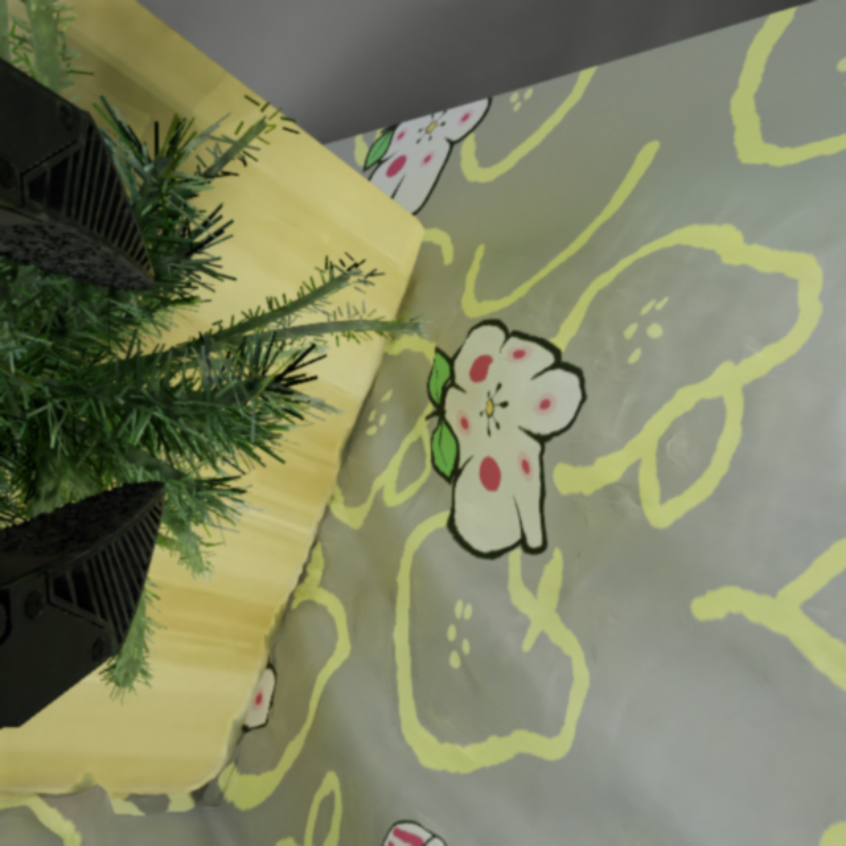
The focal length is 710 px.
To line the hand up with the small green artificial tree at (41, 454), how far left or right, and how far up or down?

6.8 cm to the left / 2.6 cm down

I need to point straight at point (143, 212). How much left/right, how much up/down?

1.0 cm to the left / 5.3 cm up

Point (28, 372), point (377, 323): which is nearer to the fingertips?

point (28, 372)

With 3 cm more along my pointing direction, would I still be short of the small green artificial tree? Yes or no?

yes

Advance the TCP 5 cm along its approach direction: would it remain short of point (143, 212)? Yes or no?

no

